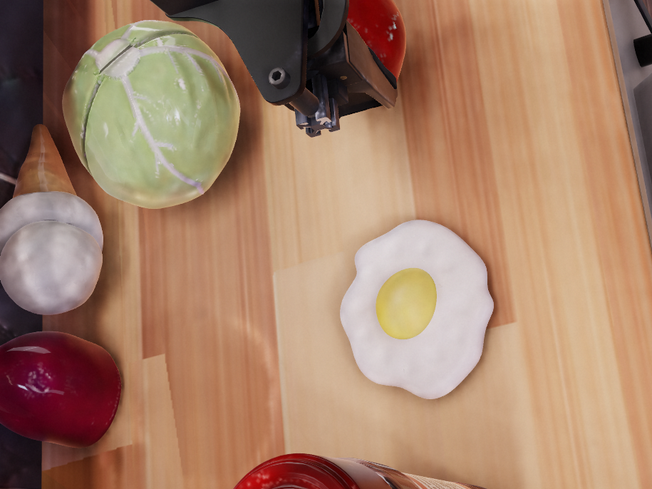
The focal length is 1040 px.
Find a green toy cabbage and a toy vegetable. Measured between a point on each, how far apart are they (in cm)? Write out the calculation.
Green toy cabbage: at (177, 85), depth ≈ 34.8 cm
Toy vegetable: at (68, 402), depth ≈ 36.8 cm
Gap in the image plane ≈ 11.6 cm
Depth gap = 36.8 - 34.8 = 2.0 cm
Straight-line distance = √(gap in the image plane² + depth gap²) = √(11.6² + 2.0²) = 11.8 cm
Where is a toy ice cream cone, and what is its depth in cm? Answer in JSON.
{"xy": [53, 266], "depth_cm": 37.2}
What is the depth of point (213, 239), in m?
0.391
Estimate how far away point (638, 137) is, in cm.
44.3
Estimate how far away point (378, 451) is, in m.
0.341
